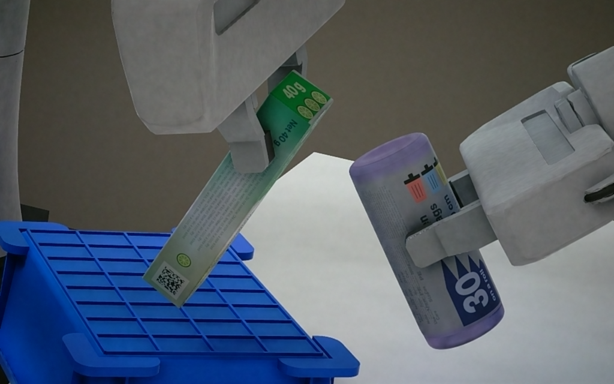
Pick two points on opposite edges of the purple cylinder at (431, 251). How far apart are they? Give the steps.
Real size: about 11.8 cm
Edge pixels: (383, 144), (472, 340)
Size in the image = sqrt((472 - 383)^2 + (340 - 144)^2) = 215 px
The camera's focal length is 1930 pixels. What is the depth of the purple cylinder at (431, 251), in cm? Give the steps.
Depth = focal length * real size / size in the image = 1930 * 11.8 / 215 = 105.9 cm
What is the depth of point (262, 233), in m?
1.523
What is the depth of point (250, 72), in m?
0.933
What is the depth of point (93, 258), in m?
1.177
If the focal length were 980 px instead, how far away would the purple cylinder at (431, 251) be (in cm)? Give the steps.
Depth = focal length * real size / size in the image = 980 * 11.8 / 215 = 53.8 cm
